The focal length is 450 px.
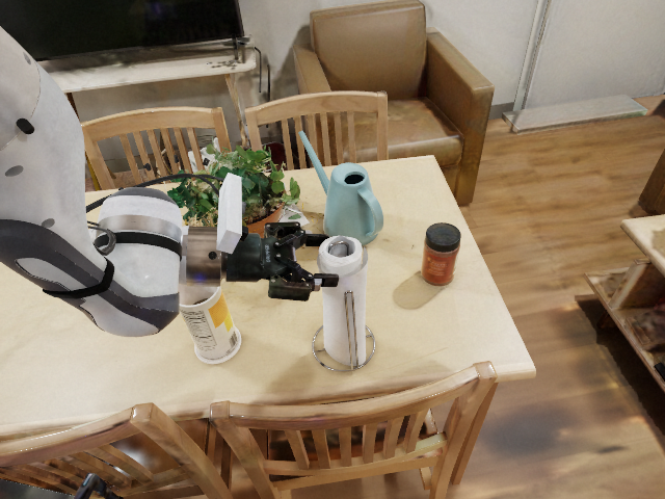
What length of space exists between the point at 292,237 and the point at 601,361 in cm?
148.1

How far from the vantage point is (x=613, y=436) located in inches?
57.50

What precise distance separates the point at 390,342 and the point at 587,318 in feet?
4.15

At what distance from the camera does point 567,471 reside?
4.571 feet

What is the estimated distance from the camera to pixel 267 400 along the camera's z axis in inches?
32.76

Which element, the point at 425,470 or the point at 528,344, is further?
the point at 528,344

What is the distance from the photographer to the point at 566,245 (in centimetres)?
208.4

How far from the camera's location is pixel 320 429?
74.7 cm

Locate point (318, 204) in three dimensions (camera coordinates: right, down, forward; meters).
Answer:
(-0.039, -0.124, 1.238)

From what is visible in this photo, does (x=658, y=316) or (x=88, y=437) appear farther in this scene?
(x=658, y=316)

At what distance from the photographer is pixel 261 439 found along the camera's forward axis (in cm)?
152.4

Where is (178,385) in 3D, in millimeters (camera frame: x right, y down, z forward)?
(-296, 261, 865)

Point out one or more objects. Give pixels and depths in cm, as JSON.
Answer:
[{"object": "dining chair", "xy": [370, 447], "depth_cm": 87.5}, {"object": "red jar", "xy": [440, 267], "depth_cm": 95.5}, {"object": "blue watering can", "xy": [350, 202], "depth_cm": 103.3}]

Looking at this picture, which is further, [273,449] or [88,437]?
[273,449]

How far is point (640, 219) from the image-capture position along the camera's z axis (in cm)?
160.5

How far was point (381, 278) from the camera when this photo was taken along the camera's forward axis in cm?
103.0

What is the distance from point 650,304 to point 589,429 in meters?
0.55

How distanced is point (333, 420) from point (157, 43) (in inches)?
78.24
